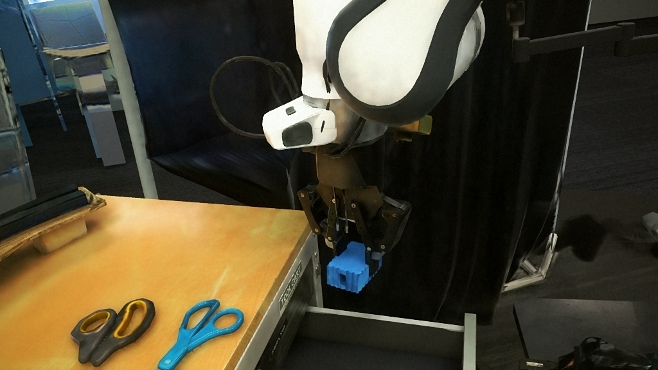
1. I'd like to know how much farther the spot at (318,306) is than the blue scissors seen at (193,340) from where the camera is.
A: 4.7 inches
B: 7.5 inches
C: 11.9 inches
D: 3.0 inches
C
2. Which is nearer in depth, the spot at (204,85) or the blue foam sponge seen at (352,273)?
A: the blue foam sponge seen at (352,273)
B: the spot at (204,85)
A
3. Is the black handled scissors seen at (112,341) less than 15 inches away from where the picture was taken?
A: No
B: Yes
A
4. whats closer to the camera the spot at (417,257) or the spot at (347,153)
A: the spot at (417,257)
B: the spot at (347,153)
B
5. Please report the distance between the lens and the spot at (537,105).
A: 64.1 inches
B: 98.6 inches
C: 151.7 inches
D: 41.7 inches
A
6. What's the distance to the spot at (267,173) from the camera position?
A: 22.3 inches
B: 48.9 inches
B
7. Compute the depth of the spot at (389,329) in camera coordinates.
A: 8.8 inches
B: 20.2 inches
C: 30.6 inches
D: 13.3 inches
C
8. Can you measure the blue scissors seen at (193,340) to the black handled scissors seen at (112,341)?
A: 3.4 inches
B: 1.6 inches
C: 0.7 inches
A
